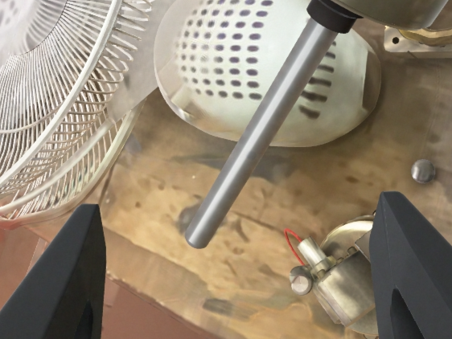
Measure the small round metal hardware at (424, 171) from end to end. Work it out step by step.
Real span ≈ 1.5 cm
Edges: (411, 171), (435, 171)
Span in the image = 435 − 411 = 24 px
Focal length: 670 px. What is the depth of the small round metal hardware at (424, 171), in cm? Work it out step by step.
Distance from the camera = focal length × real span ÷ span in the image = 670 × 1.5 ÷ 24 = 41.9 cm
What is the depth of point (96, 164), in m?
0.588
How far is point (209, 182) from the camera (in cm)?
53.3
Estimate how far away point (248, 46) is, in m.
0.368
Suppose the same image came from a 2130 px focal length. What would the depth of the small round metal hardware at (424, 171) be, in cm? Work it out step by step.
Distance from the camera = focal length × real span ÷ span in the image = 2130 × 1.5 ÷ 24 = 133.1 cm
